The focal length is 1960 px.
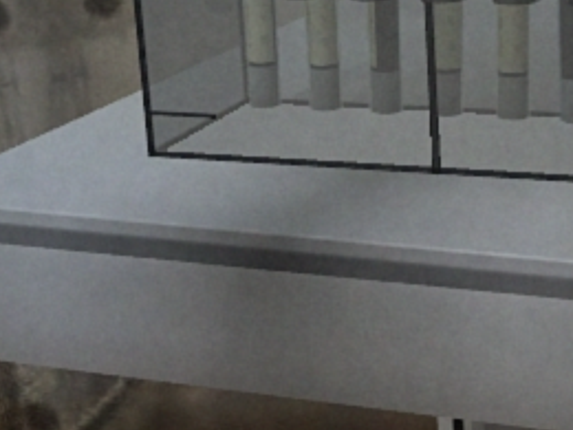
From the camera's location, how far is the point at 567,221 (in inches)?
17.67

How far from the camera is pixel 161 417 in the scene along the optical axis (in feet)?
3.159

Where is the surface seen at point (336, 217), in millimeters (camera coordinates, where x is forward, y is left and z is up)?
(465, -12, -1)

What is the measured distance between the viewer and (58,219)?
486 millimetres

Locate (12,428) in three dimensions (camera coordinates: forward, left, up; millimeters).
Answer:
(950, 131, -102)

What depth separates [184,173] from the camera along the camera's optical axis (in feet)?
1.675

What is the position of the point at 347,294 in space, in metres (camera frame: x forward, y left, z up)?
(0.444, -0.014, -0.018)

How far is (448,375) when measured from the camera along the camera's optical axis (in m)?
0.431

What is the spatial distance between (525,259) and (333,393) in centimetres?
5.4

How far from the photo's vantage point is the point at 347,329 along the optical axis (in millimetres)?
443

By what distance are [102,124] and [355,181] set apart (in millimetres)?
102

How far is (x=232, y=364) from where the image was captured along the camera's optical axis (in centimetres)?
45.7

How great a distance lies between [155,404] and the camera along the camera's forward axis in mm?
960

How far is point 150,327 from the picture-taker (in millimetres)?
467
